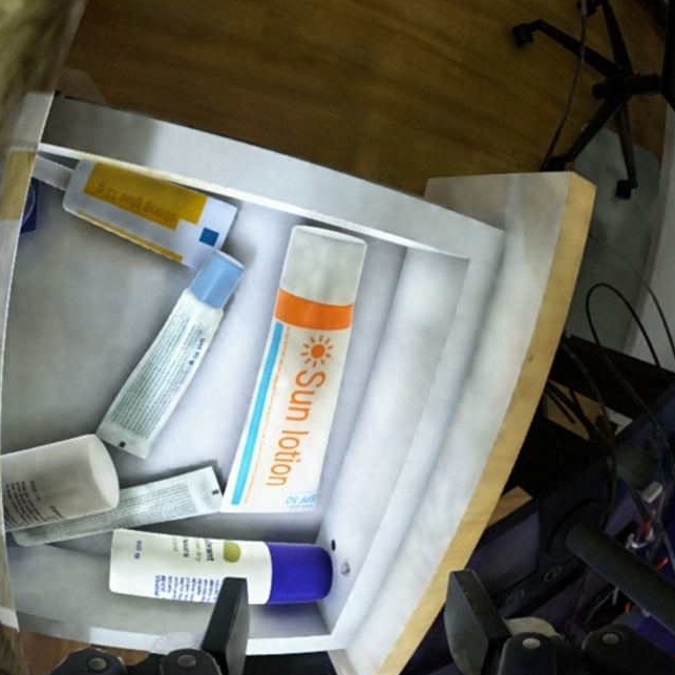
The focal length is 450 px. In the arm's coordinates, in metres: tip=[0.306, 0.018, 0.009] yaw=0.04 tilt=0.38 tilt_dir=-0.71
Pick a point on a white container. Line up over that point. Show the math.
White container: at (46, 500)
Going straight down, the gripper lands at: (278, 452)
Gap right in the image ≈ -0.111 m
Gap up in the image ≈ -0.008 m
Image right, in the arm's axes = (cos(yaw), sin(yaw)) = (cos(0.04), sin(0.04)) = (0.999, 0.040)
Image up, in the arm's axes = (-sin(yaw), cos(yaw)) = (-0.040, 0.999)
Move = gap right × image right + gap up × image up = -0.111 × (0.999, 0.040) + (-0.008) × (-0.040, 0.999) = (-0.111, -0.012) m
Target = tip + move = (0.306, 0.018) + (-0.111, -0.012) = (0.195, 0.006) m
Length of the move = √((-0.111)² + (-0.012)²) = 0.112 m
Lined up before moving (within 0.02 m)? 0.112 ≥ 0.02, so no
